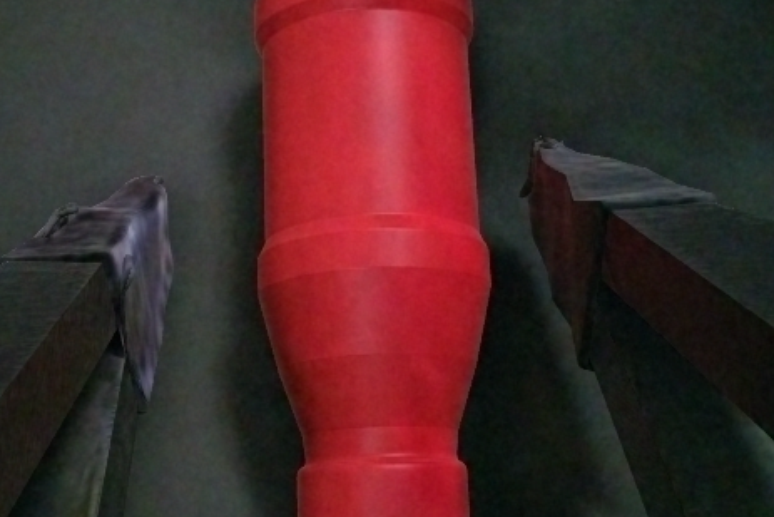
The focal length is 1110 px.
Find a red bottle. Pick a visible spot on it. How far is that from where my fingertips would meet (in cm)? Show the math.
Where the fingertips would meet: at (341, 179), depth ≈ 15.2 cm
Red bottle: at (340, 129), depth ≈ 13.7 cm
Forward = object depth - fingertip depth = 13.7 - 15.2 = -1.5 cm
Right of the fingertips ≈ -0.1 cm
Down from the fingertips ≈ -0.5 cm
Straight-line distance = sqrt(forward^2 + right^2 + down^2) = sqrt((-1.5)^2 + (-0.1)^2 + (-0.5)^2) = 1.6 cm
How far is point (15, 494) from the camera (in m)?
0.09
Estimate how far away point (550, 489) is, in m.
0.15
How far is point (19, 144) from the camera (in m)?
0.17
